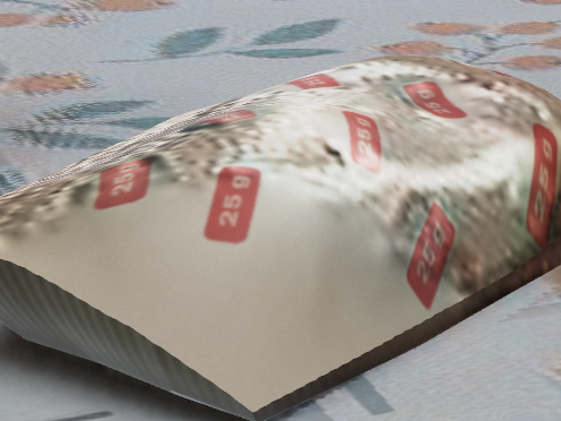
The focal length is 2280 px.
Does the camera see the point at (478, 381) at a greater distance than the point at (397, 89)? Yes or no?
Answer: No.
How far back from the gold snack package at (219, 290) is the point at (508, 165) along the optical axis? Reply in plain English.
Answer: Measured from the camera, the point at (508, 165) sits behind the gold snack package at (219, 290) by 68 millimeters.
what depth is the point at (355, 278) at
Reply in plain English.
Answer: The depth of the point at (355, 278) is 442 millimeters.
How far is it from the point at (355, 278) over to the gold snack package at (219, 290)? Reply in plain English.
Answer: The point at (355, 278) and the gold snack package at (219, 290) are 33 millimeters apart.
